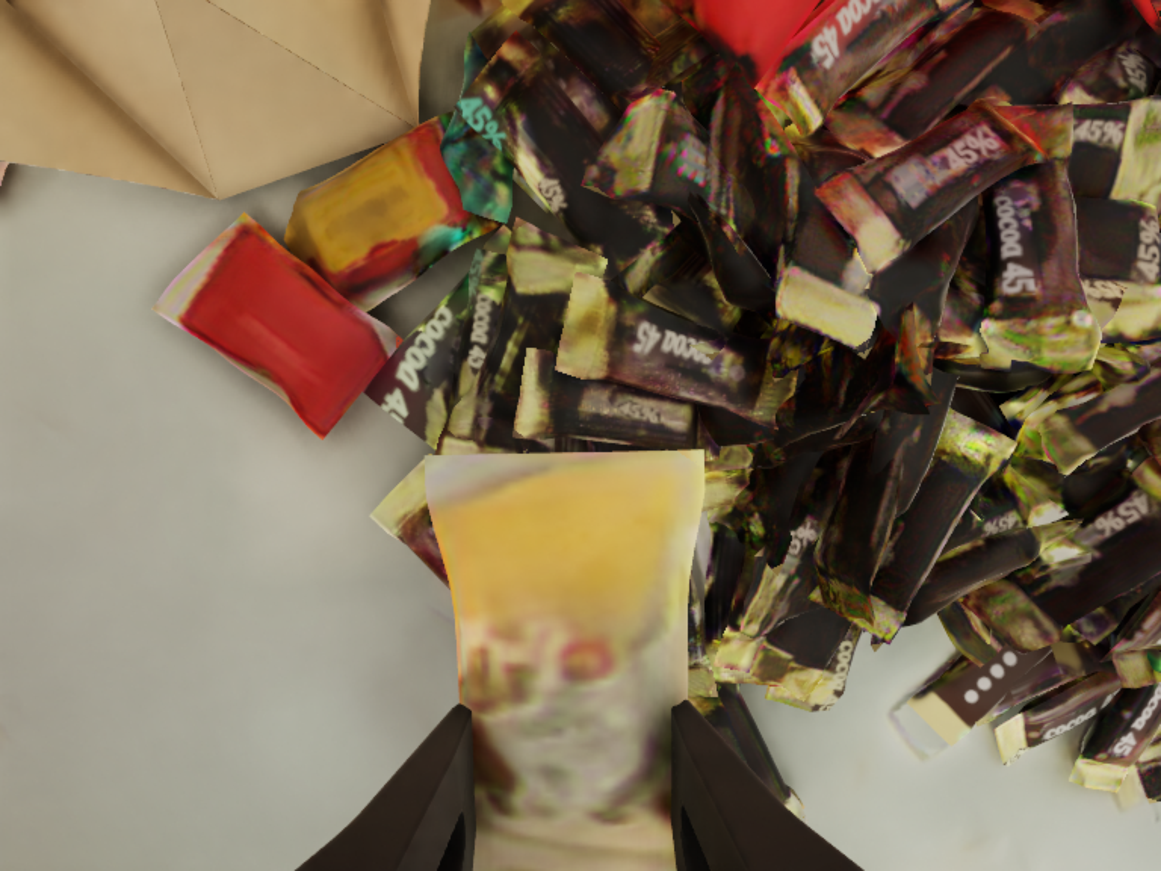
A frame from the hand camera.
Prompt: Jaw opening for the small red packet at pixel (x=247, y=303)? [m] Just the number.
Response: 0.035

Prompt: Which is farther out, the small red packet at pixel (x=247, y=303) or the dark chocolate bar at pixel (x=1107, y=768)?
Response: dark chocolate bar

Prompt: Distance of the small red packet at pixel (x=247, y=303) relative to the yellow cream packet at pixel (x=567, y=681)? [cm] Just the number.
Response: 14.8

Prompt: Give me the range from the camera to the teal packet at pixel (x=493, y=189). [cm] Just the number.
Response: 18.8

